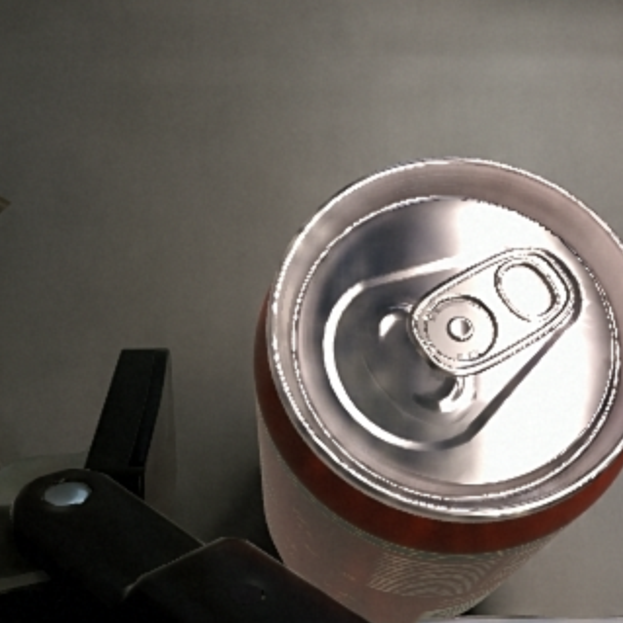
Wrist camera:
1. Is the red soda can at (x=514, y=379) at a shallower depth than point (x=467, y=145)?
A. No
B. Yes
B.
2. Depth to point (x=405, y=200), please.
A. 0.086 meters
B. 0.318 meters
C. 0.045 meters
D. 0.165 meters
D.
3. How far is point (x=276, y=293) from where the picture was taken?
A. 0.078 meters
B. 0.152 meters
B.
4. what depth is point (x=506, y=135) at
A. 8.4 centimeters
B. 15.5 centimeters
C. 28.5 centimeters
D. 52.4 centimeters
C.
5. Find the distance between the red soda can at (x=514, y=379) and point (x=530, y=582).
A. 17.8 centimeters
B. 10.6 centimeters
B.
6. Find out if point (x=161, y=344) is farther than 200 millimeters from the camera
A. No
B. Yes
B.
